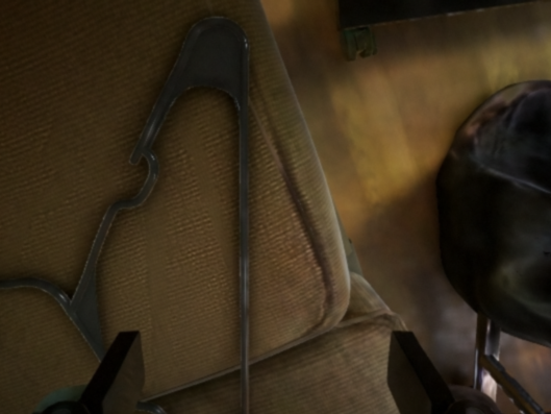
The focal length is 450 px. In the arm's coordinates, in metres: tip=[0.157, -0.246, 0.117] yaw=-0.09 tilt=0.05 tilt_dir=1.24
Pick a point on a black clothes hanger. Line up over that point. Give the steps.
Black clothes hanger: pixel (220, 52)
Going straight down, the gripper lands at: (260, 224)
Gap right in the picture: about -0.027 m
Gap up in the picture: about 0.118 m
Picture right, in the arm's axes = (cos(yaw), sin(yaw)) = (cos(-0.09), sin(-0.09)) = (0.996, -0.090)
Picture up, in the arm's axes = (-sin(yaw), cos(yaw)) = (0.090, 0.996)
Move = gap right * picture right + gap up * picture up = -0.027 * (0.996, -0.090) + 0.118 * (0.090, 0.996) = (-0.016, 0.120) m
New position = tip + move = (0.157, -0.246) + (-0.016, 0.120) = (0.141, -0.126) m
Distance to move = sqrt((-0.016)^2 + 0.120^2) = 0.121 m
Lined up before the move (within 0.02 m)? 0.121 >= 0.02, so no
